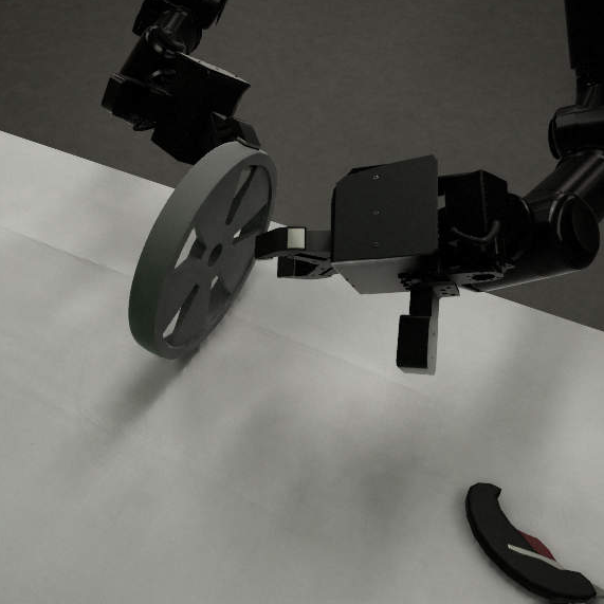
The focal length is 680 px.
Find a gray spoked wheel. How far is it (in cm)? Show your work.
Position in the image: (157, 270)
Edge pixels: (150, 352), (251, 149)
Size in pixels = √((251 - 150)² + (352 - 149)²) = 227 px
True size ≈ 26.7 cm
Distance = focal length · true size / size in pixels = 680 · 26.7 / 227 = 80.0 cm
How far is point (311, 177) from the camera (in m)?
2.413
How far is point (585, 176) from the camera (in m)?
0.726
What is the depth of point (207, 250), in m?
0.838
